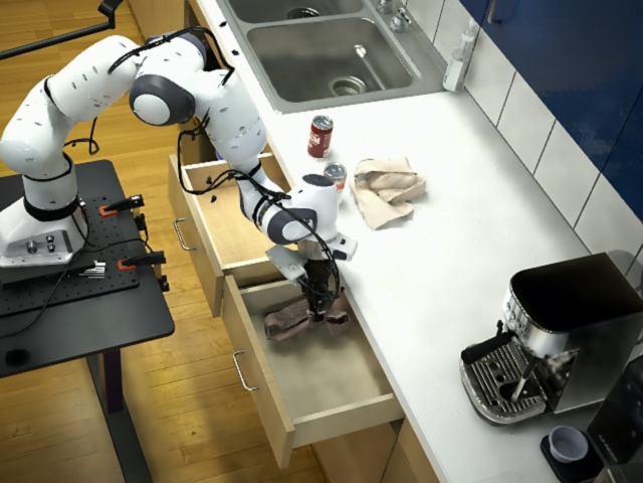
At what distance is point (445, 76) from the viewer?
258.7 centimetres

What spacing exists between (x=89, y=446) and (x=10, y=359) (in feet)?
2.64

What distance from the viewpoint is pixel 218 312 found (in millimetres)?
2184

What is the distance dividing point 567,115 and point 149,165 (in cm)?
216.5

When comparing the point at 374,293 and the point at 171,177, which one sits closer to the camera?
the point at 374,293

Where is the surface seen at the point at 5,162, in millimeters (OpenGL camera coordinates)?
(-622, 155, -1774)

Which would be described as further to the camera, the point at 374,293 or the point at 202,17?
the point at 202,17

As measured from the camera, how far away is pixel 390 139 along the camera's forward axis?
2428 millimetres

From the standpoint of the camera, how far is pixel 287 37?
276.9 cm

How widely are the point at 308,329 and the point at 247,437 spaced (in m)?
0.70

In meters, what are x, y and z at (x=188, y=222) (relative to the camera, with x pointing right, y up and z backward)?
(-0.334, 0.047, -2.263)

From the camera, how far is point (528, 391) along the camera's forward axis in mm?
1870

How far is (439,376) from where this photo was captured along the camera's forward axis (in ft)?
6.28

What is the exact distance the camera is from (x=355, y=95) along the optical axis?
254.5 cm

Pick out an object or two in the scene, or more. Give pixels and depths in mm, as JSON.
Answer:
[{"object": "beige cloth", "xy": [367, 200], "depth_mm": 2215}, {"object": "clear soap pump bottle", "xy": [460, 72], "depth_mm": 2550}]

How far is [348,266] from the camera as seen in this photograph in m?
2.10

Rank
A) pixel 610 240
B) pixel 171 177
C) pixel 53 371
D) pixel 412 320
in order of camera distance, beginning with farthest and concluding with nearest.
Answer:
pixel 53 371 > pixel 171 177 > pixel 610 240 > pixel 412 320

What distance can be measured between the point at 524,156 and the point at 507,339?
31.01 inches
